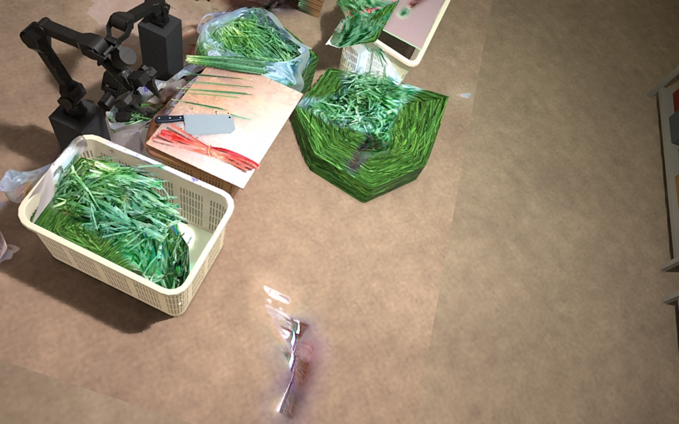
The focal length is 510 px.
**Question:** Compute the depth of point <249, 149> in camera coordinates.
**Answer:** 2.11 m

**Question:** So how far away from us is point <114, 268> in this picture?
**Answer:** 1.79 m

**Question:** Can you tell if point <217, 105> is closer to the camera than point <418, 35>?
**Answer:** yes

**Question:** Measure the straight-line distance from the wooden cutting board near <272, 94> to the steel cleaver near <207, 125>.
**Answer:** 0.34 m

